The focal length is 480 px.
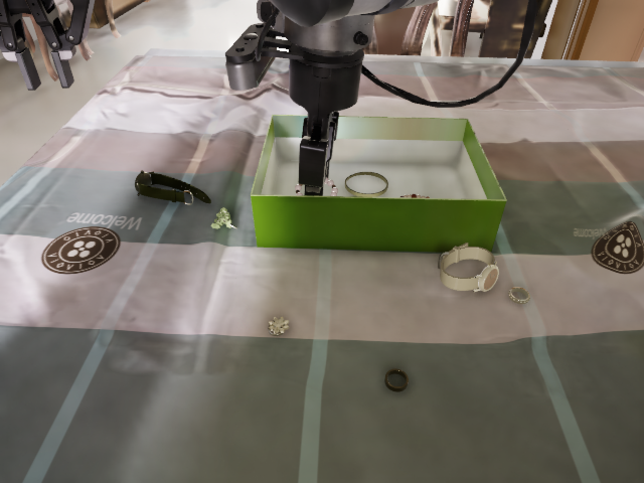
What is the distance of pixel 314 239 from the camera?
1.827 ft

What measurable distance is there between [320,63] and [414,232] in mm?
209

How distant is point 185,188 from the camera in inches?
25.47

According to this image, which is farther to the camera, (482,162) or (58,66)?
(482,162)

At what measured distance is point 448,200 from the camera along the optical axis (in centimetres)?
51.5

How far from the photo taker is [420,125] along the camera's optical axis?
2.225ft

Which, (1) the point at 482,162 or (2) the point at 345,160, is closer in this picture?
(1) the point at 482,162

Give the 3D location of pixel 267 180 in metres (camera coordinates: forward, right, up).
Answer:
(0.628, -0.071, 0.079)

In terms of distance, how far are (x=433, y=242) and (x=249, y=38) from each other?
0.295 m

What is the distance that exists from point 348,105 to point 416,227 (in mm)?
154

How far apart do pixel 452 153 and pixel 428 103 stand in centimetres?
24.0

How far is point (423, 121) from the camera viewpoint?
2.211 feet

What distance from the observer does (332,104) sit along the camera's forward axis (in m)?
0.489

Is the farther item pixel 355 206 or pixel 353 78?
pixel 355 206

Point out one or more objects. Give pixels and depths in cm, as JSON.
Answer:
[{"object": "black strap watch", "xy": [145, 177], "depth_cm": 64.0}, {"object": "beige watch", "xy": [482, 280], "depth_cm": 49.7}]

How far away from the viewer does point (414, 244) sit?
1.825 feet

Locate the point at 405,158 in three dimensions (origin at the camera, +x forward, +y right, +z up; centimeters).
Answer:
(71.1, 12.2, 12.2)

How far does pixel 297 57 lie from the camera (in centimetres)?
46.6
